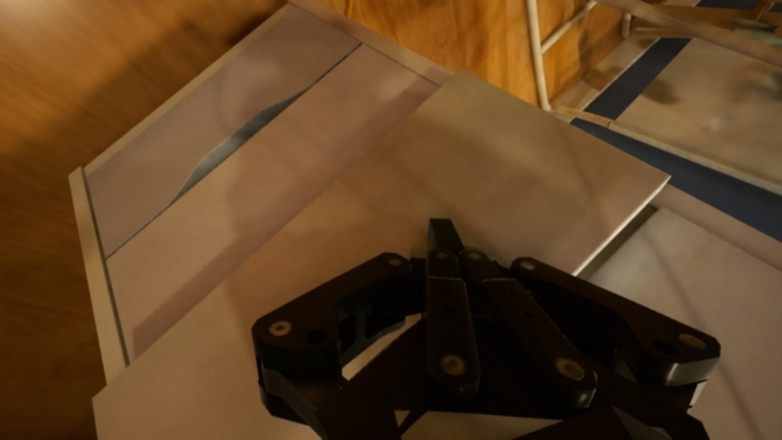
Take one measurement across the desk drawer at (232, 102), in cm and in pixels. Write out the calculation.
Physical size ≈ 32.1 cm
Edge pixels: (96, 218), (327, 23)
Size in the image = √((327 - 96)² + (218 - 23)²) = 302 px
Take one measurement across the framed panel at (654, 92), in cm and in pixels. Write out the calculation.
Physical size ≈ 28.1 cm
Edge pixels: (642, 141), (675, 13)
Size in the image = √((675 - 642)² + (141 - 13)²) = 132 px
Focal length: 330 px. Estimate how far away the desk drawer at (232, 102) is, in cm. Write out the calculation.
Depth = focal length × physical size / size in the image = 330 × 32.1 / 302 = 35.1 cm
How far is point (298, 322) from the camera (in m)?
0.089
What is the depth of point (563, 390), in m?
0.069
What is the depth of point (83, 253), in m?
0.324
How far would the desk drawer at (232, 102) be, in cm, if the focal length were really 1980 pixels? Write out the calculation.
Depth = focal length × physical size / size in the image = 1980 × 32.1 / 302 = 210.5 cm
